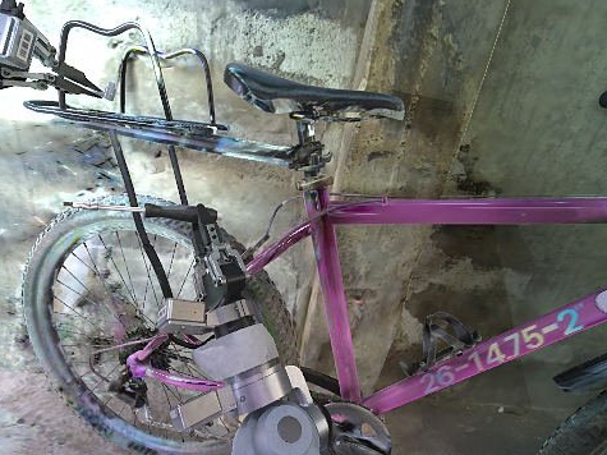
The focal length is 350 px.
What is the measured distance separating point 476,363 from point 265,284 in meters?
0.371

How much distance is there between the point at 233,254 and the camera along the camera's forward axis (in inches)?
16.87

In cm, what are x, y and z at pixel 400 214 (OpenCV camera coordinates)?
(14.8, -2.1, 53.7)

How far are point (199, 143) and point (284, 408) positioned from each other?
0.414m

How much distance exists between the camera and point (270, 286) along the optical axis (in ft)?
2.058

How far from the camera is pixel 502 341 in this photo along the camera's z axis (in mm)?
547

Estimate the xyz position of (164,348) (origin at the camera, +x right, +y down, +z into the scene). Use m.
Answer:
(-0.281, 0.243, 0.714)

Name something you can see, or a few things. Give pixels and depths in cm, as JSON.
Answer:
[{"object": "black handled screwdriver", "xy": [148, 211], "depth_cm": 42.9}, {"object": "black bottle cage", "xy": [435, 331], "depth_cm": 55.4}, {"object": "bicycle", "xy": [545, 335], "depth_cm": 52.1}]

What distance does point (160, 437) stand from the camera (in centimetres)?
82.5

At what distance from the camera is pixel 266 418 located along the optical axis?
14.39 inches

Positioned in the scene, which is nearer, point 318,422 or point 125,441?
point 318,422

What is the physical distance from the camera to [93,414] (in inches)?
33.10

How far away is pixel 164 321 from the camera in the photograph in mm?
373

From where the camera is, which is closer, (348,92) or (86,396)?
(348,92)

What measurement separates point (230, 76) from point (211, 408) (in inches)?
16.48

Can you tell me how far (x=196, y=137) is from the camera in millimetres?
577

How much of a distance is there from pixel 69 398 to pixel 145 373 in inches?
12.69

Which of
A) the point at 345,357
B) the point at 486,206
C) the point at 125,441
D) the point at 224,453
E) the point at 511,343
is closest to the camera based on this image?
the point at 486,206
